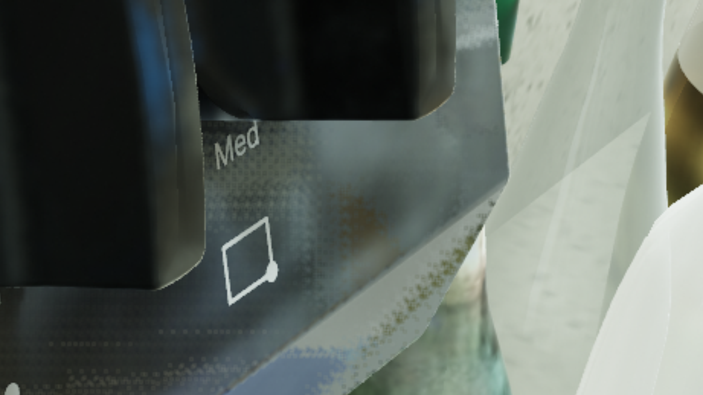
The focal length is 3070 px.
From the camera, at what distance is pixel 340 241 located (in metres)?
0.484

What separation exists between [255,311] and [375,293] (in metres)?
0.040

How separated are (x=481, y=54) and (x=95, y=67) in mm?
154

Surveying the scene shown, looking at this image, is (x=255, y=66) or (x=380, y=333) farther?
(x=380, y=333)

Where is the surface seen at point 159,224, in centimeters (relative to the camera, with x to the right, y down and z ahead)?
(-2.4, 0.3, 37.7)

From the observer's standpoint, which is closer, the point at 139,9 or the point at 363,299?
the point at 139,9

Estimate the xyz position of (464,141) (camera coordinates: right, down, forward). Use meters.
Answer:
(0.019, -0.009, 0.515)

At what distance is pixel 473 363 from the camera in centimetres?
60.4

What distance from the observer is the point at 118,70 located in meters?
0.370

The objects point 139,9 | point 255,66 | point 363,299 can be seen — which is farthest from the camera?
point 363,299

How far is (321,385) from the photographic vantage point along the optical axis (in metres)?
0.510

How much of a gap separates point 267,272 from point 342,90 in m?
0.043

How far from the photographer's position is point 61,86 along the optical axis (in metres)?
0.375

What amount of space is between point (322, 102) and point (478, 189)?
89 millimetres

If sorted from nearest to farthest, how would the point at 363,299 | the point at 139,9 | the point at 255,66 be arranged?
the point at 139,9 < the point at 255,66 < the point at 363,299

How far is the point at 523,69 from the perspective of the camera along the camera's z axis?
915mm

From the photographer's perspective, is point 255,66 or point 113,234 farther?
point 255,66

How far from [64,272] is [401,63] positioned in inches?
2.62

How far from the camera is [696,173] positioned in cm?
71.1

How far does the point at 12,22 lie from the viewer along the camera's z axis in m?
0.375

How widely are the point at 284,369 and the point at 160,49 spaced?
12.0 cm

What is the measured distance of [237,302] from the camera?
1.511ft

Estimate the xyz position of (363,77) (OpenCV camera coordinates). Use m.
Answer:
(0.002, -0.017, 0.431)
